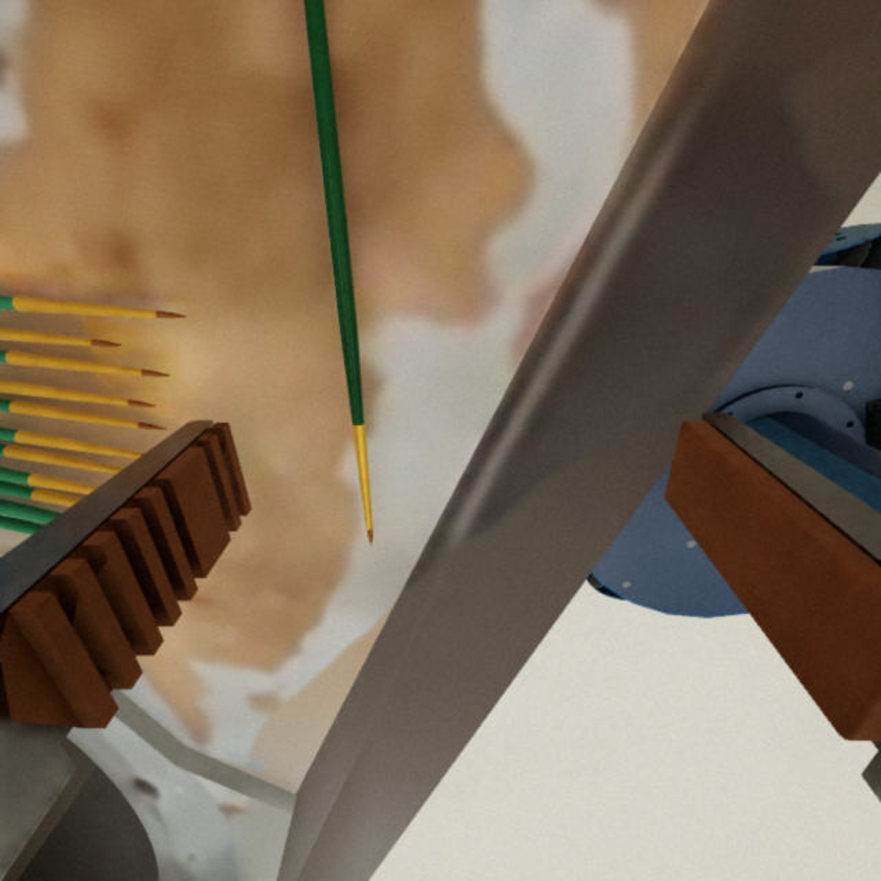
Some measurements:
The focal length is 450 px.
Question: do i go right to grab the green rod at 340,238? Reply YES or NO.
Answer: NO

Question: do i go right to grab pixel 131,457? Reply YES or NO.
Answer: NO

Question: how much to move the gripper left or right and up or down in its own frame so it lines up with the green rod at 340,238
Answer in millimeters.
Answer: Left 24 millimeters; up 30 millimeters

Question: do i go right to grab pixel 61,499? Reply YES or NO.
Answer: NO

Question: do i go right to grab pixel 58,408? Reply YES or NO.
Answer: NO

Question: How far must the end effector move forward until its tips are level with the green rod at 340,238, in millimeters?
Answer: About 42 millimeters

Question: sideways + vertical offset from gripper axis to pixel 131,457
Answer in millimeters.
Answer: Left 83 millimeters; down 21 millimeters

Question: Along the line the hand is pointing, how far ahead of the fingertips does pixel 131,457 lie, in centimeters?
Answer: About 3.8 centimeters

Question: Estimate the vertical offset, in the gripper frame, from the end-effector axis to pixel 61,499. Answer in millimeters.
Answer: Down 34 millimeters

